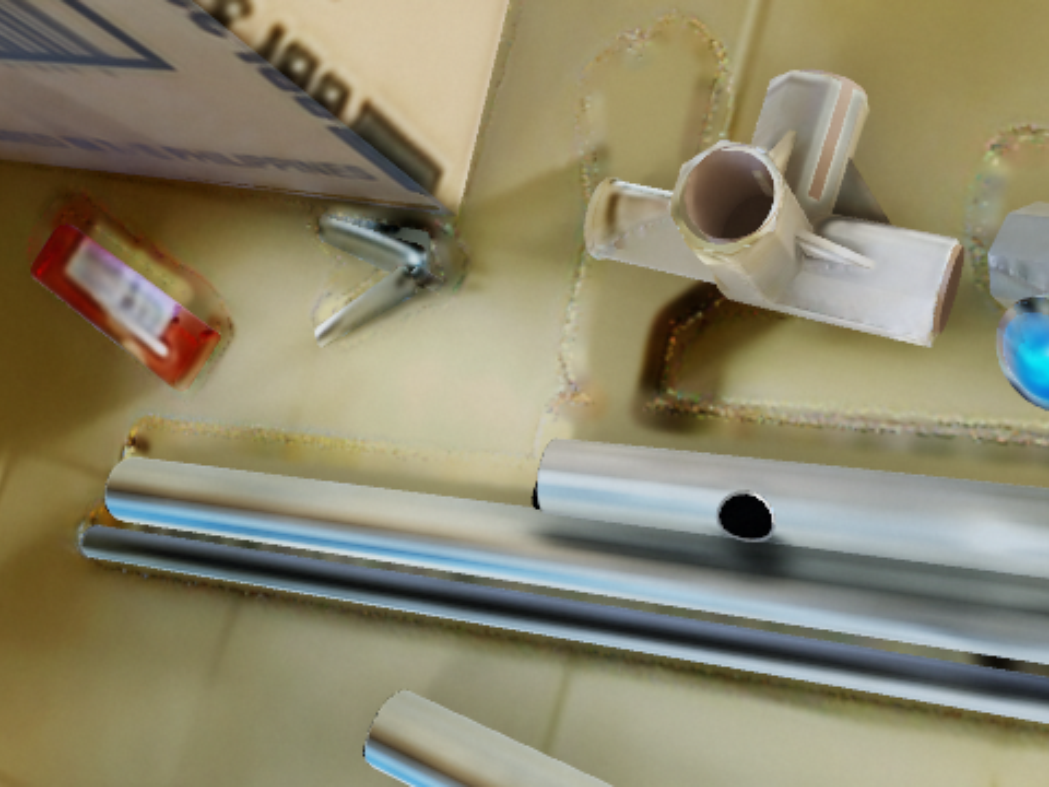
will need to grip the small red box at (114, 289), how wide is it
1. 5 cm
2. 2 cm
2.
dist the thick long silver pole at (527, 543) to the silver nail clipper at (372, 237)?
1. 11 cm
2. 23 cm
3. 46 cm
1.
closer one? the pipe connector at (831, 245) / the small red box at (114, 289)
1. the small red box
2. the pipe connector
2.
